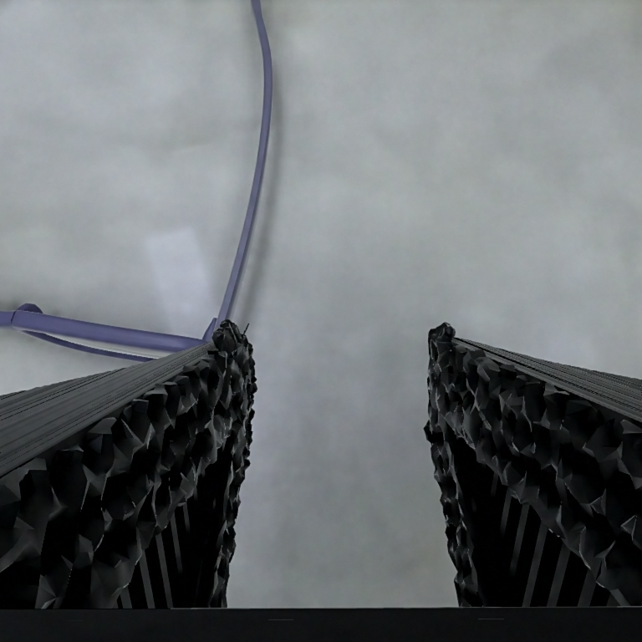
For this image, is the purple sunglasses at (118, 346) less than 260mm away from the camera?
yep
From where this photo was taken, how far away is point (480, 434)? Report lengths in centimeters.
It's 7.3cm away.
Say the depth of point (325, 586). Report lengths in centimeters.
Depth: 19.9cm.
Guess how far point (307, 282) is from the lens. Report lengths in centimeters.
Around 21.3cm.
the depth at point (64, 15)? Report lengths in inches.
Maybe 8.6in.
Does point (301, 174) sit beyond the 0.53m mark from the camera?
nope
